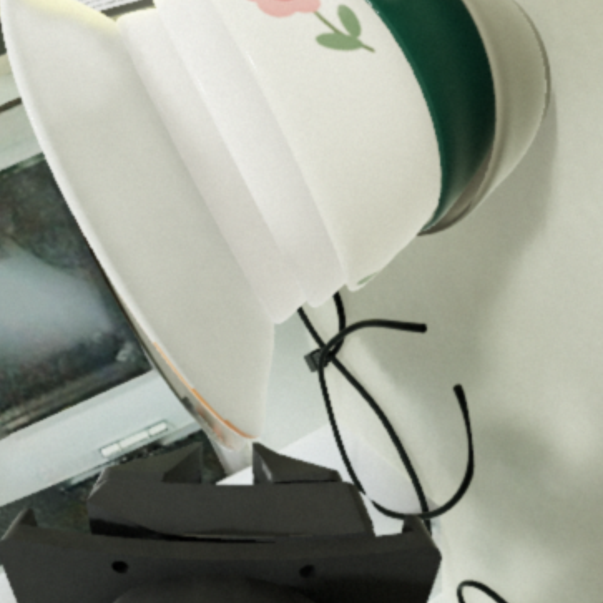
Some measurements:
the black power cord @ (361, 391) distance from lens: 17.5 inches
distance camera to the flowered bowl @ (279, 17): 3.7 inches
the deep plate @ (92, 115) camera range: 3.1 inches
